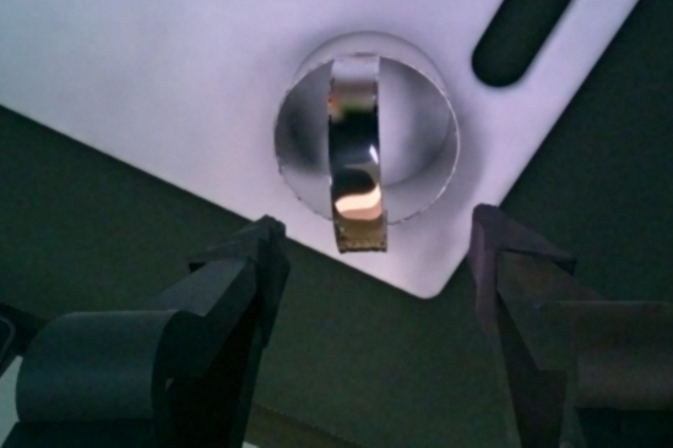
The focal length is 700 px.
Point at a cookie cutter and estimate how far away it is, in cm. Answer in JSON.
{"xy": [352, 187], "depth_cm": 19.7}
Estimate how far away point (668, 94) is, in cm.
27.7
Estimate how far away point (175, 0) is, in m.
0.252
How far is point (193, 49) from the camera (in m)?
0.259
